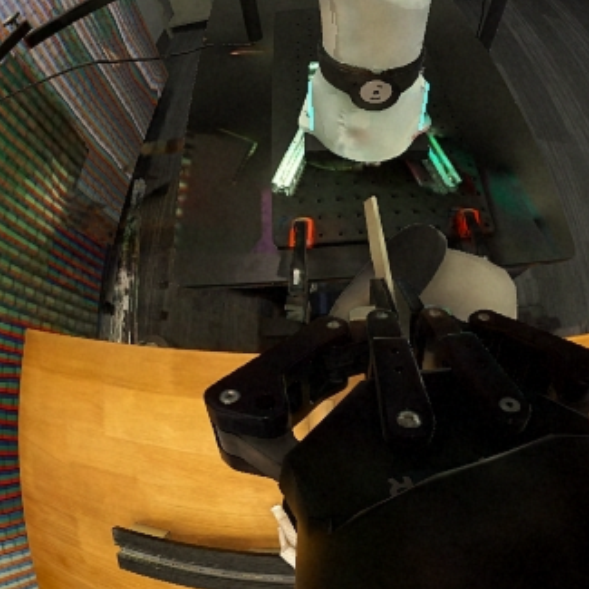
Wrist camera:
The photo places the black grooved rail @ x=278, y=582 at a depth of 320 millimeters.
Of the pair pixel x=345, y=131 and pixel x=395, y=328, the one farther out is pixel x=345, y=131.
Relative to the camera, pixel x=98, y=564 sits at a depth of 389 millimeters.
